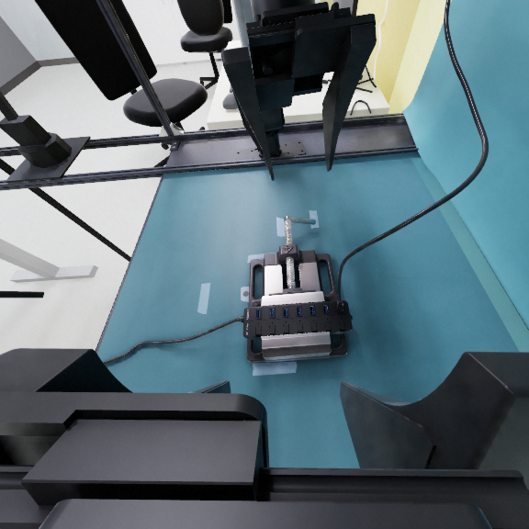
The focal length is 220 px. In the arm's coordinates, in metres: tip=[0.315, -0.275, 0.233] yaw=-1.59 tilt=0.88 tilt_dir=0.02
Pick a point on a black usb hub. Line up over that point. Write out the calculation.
Black usb hub: at (326, 321)
Where the gripper would land: (295, 387)
Error right in the picture ≈ 0.049 m
Error up in the picture ≈ 0.085 m
Picture right, in the arm's axes = (cos(yaw), sin(yaw)) = (cos(-1.59), sin(-1.59)) = (-0.019, -1.000)
Picture up, in the arm's axes = (-sin(yaw), cos(yaw)) = (1.000, -0.019)
Move = error right × picture right + error up × picture up = 0.049 × (-0.019, -1.000) + 0.085 × (1.000, -0.019) = (0.084, -0.051) m
Target = tip + move = (0.315, -0.275) + (0.084, -0.051) = (0.399, -0.326) m
Distance to move = √(0.084² + (-0.051)²) = 0.098 m
Already lined up (within 0.02 m)? 0.098 ≥ 0.02, so no
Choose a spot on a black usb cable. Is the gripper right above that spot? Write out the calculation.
Black usb cable: at (389, 232)
Where the gripper would land: (295, 387)
Error right in the picture ≈ 0.081 m
Error up in the picture ≈ 0.102 m
Picture right, in the arm's axes = (cos(yaw), sin(yaw)) = (cos(-1.59), sin(-1.59)) = (-0.019, -1.000)
Picture up, in the arm's axes = (-sin(yaw), cos(yaw)) = (1.000, -0.019)
Move = error right × picture right + error up × picture up = 0.081 × (-0.019, -1.000) + 0.102 × (1.000, -0.019) = (0.100, -0.083) m
Target = tip + move = (0.315, -0.275) + (0.100, -0.083) = (0.415, -0.358) m
Distance to move = √(0.100² + (-0.083)²) = 0.130 m
Lined up (within 0.02 m)? 0.130 ≥ 0.02, so no
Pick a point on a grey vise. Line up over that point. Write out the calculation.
Grey vise: at (286, 257)
Where the gripper would land: (295, 387)
Error right in the picture ≈ -0.013 m
Error up in the picture ≈ 0.207 m
Picture right, in the arm's axes = (cos(yaw), sin(yaw)) = (cos(-1.59), sin(-1.59)) = (-0.019, -1.000)
Picture up, in the arm's axes = (-sin(yaw), cos(yaw)) = (1.000, -0.019)
Move = error right × picture right + error up × picture up = -0.013 × (-0.019, -1.000) + 0.207 × (1.000, -0.019) = (0.207, 0.009) m
Target = tip + move = (0.315, -0.275) + (0.207, 0.009) = (0.522, -0.266) m
Distance to move = √(0.207² + 0.009²) = 0.207 m
Already lined up (within 0.02 m)? 0.207 ≥ 0.02, so no
